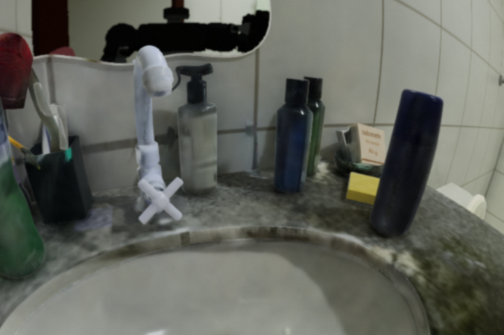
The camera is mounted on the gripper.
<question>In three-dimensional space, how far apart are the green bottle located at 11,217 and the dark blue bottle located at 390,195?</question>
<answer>roughly 37.8 cm</answer>
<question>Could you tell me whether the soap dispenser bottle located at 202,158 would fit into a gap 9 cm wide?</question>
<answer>yes</answer>
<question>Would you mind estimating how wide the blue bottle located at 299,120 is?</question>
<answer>roughly 4.6 cm</answer>
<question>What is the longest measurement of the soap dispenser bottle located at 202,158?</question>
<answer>roughly 12.1 cm</answer>
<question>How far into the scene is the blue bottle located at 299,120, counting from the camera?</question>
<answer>roughly 30.9 cm</answer>
